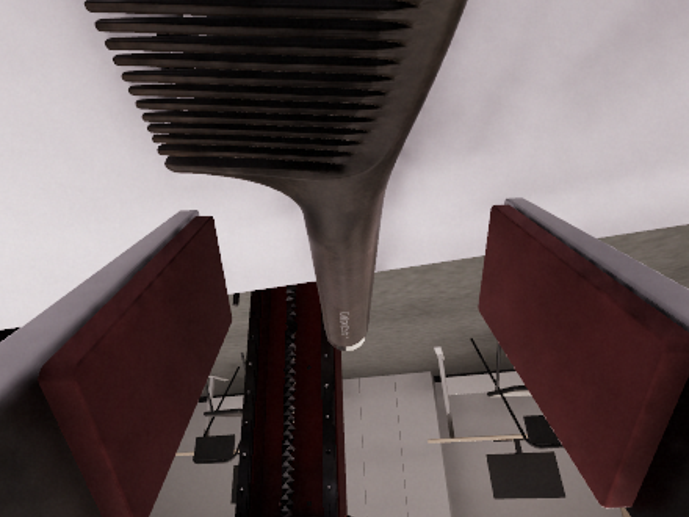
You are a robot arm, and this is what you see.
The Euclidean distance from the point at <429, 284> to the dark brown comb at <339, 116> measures one hundred ninety-three centimetres.
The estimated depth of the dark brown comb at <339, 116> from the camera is seven centimetres.
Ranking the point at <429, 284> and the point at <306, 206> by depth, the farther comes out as the point at <429, 284>.
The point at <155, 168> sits nine centimetres from the camera.
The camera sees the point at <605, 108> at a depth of eight centimetres.
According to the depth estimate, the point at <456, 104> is seven centimetres from the camera.
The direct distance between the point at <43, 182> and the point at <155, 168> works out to three centimetres.
